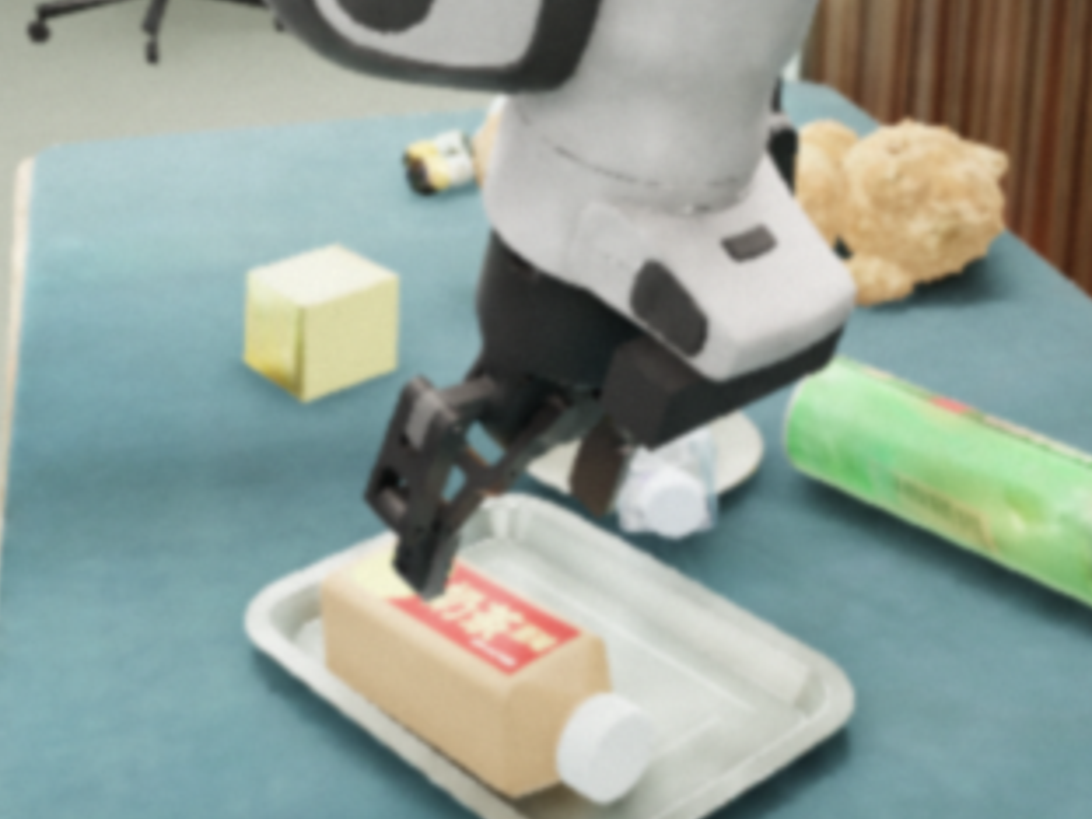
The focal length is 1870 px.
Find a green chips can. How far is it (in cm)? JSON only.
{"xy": [1041, 512], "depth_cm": 85.9}
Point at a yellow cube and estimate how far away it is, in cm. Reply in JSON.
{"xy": [334, 320], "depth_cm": 108.5}
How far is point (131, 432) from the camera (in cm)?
106.2
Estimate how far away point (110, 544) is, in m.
0.950
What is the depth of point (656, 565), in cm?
88.5
